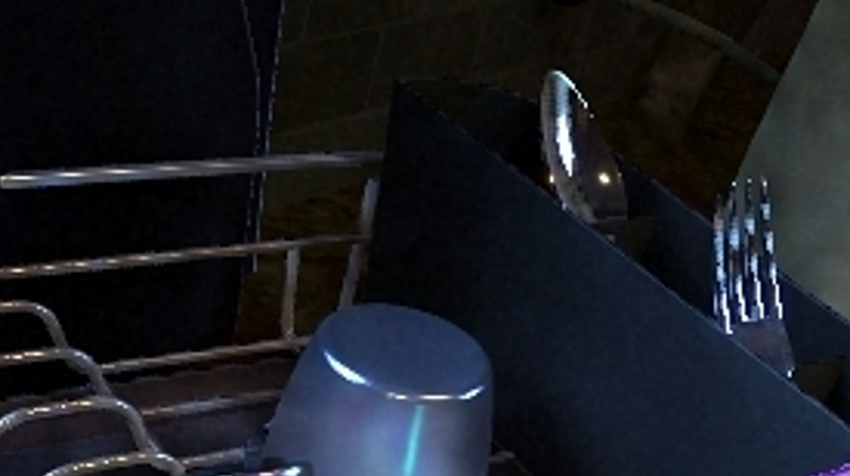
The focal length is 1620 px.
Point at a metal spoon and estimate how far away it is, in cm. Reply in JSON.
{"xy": [564, 131], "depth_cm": 57.3}
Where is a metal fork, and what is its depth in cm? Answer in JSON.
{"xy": [771, 329], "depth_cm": 51.9}
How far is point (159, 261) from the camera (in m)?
0.593
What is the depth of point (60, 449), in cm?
60.4
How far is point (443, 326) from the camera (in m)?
0.555
